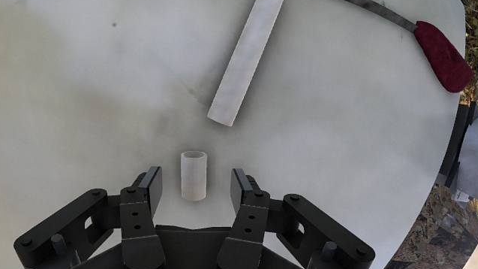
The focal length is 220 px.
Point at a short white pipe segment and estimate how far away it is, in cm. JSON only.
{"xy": [196, 161], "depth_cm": 15.4}
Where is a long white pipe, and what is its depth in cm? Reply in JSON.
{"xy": [246, 62], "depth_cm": 14.1}
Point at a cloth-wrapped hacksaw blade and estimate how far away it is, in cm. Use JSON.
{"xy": [434, 44], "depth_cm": 14.7}
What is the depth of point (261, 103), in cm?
16.7
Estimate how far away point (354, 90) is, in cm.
17.0
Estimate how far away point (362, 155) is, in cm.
18.4
